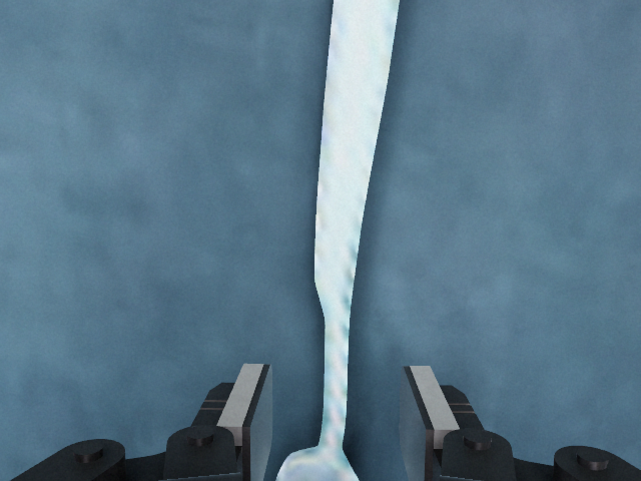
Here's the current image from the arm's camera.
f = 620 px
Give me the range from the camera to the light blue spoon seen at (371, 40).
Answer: about 16.5 cm
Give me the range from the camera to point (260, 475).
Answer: about 13.7 cm
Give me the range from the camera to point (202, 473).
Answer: about 10.1 cm
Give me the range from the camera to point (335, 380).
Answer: about 17.7 cm
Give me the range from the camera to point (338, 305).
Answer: about 17.6 cm
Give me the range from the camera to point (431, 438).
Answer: about 11.9 cm
